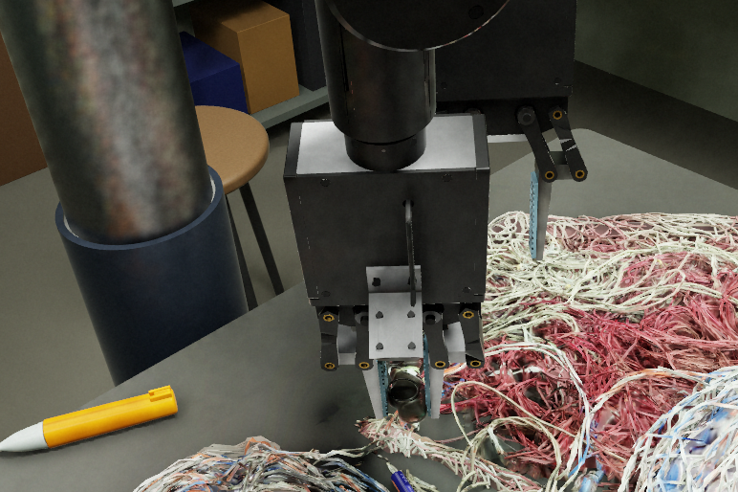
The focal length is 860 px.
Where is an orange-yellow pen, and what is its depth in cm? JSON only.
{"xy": [115, 415], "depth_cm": 69.5}
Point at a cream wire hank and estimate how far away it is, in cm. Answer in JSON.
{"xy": [578, 250], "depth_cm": 79.0}
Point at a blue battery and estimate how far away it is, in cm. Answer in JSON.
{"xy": [397, 480], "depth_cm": 63.5}
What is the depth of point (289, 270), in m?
2.050
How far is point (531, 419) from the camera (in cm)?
65.4
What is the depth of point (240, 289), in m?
0.864
